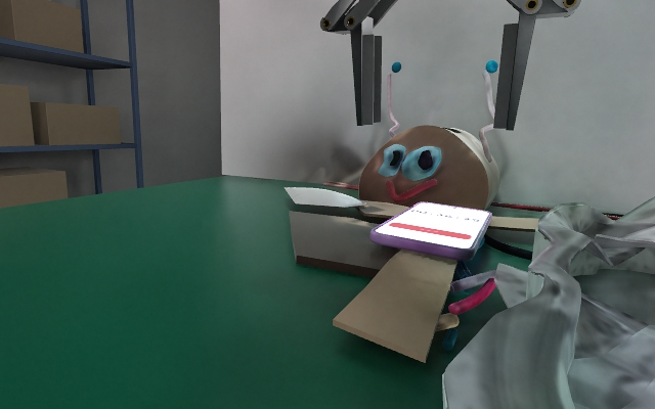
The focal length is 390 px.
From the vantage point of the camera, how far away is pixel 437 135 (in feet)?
1.462

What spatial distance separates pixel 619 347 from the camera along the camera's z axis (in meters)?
0.175

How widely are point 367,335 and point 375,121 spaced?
0.175 metres

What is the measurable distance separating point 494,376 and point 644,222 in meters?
0.228

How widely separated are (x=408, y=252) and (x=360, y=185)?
0.732ft

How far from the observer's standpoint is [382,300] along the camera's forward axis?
7.99 inches

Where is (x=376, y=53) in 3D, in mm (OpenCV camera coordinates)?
(35, -109, 281)

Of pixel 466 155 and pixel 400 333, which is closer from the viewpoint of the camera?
pixel 400 333

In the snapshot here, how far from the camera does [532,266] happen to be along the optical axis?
0.589 ft

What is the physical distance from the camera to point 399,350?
0.162 m

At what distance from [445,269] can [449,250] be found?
1.8 cm

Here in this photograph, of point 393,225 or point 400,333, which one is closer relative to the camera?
point 400,333

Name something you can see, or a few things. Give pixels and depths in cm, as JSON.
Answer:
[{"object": "smartphone", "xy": [426, 223], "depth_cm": 32.9}, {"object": "white paper", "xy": [318, 196], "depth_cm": 44.7}, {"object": "brown bug craft", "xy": [410, 181], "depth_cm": 46.5}, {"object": "flat cardboard cutout", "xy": [410, 278], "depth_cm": 23.2}]

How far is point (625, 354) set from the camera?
0.172 metres

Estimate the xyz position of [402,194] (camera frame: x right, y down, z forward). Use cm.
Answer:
(9.0, -1.2, 46.6)

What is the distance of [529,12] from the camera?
218 mm

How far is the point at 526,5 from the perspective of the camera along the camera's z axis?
21.8 centimetres

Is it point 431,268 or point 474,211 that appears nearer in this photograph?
point 431,268
